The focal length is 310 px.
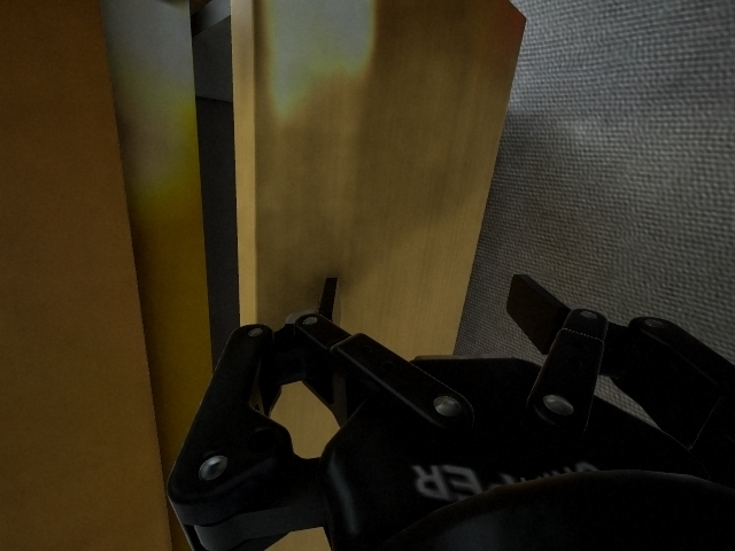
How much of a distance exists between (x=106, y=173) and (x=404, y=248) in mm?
165

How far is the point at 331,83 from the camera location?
0.12m

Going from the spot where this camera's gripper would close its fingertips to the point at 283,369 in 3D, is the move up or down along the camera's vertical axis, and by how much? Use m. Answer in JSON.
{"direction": "down", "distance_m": 0.029}

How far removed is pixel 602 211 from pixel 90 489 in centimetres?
59.0

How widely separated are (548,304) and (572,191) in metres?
0.41

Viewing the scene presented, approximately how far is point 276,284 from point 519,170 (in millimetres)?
478

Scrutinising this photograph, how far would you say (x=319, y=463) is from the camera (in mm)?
68

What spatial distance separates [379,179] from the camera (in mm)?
160

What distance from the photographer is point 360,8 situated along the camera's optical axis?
0.12 m

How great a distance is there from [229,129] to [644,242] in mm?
601

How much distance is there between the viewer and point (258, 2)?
0.10m

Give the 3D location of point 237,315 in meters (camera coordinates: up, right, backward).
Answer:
(-0.074, -0.243, -0.576)

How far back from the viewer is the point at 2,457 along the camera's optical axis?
16.3cm

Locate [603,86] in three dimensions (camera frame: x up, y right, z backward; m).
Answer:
(0.243, 0.304, -0.398)

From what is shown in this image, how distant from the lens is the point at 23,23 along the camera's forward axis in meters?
0.13

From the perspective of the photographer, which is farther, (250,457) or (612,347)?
(612,347)

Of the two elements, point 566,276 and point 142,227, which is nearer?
point 142,227

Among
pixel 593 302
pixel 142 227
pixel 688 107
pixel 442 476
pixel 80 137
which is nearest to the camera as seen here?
pixel 442 476

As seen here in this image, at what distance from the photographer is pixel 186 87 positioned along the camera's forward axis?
19.1 centimetres

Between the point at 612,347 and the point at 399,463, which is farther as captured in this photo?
the point at 612,347

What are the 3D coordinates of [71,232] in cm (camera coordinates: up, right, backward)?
(2.2, -14.9, -15.6)

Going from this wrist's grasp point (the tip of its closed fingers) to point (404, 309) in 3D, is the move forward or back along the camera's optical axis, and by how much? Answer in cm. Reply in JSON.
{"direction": "forward", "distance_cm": 4.6}

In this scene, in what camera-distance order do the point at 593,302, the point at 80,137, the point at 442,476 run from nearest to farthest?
1. the point at 442,476
2. the point at 80,137
3. the point at 593,302

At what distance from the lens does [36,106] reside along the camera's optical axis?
0.444ft

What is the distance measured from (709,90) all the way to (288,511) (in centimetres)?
53.8

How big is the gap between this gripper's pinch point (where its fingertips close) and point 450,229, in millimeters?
76

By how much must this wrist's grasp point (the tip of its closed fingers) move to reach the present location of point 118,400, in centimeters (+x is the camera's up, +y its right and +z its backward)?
(-7.5, -18.6, -2.6)
